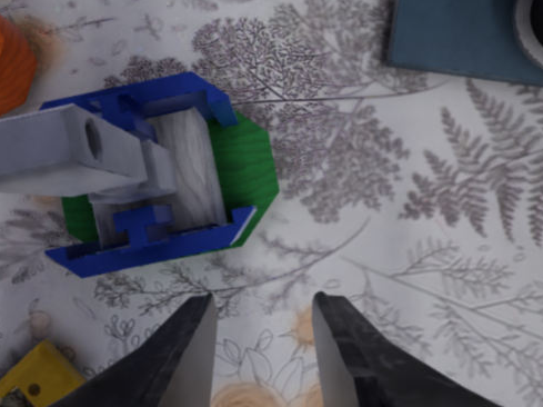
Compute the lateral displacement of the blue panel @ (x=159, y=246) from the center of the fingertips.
left 1.3 inches
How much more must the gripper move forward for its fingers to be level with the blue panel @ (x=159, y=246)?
1.7 inches
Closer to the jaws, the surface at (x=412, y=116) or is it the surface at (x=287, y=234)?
the surface at (x=287, y=234)
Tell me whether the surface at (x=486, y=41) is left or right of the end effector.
right
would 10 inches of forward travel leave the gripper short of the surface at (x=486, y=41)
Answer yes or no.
no
